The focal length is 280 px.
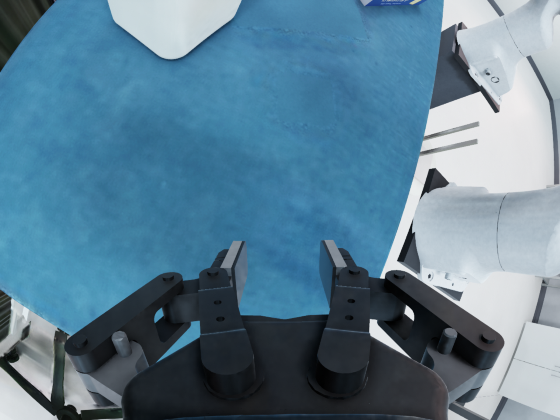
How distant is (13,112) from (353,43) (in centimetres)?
48.9

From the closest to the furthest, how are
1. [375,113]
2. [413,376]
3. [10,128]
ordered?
[413,376], [10,128], [375,113]

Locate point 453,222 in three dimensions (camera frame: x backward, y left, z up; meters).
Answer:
(-0.334, -0.242, -0.017)

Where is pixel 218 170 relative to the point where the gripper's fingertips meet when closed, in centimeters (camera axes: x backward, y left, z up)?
(-14.7, 6.9, 7.2)

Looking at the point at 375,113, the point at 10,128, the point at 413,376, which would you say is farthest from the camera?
the point at 375,113

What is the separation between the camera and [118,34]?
0.830ft

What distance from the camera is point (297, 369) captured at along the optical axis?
6.2cm

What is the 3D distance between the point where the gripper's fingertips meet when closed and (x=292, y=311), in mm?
201

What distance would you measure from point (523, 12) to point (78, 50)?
79.7 cm

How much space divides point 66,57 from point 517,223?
0.576m

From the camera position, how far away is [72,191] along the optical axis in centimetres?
23.9

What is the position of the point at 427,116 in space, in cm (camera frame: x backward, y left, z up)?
(-42.8, -26.4, 16.8)

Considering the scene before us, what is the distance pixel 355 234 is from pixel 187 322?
0.290 metres

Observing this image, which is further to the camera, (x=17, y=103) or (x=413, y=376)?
(x=17, y=103)

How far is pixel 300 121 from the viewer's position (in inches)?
13.23

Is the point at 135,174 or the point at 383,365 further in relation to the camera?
the point at 135,174

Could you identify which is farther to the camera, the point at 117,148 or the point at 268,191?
the point at 268,191

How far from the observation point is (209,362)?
0.054m

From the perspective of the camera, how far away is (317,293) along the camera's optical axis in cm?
34.0

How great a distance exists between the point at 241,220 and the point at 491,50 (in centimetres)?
65.1

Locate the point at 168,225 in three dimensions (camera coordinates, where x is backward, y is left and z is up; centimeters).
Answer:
(-27.8, 11.9, -1.7)

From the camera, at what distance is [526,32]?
0.328 metres

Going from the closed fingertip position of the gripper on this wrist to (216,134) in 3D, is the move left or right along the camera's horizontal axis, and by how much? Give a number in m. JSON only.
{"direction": "left", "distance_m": 0.074}

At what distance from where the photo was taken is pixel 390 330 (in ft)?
0.330

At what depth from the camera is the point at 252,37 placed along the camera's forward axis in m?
0.315

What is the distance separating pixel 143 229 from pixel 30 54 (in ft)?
0.932

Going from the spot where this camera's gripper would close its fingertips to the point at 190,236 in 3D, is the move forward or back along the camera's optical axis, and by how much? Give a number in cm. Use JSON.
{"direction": "forward", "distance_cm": 13.5}
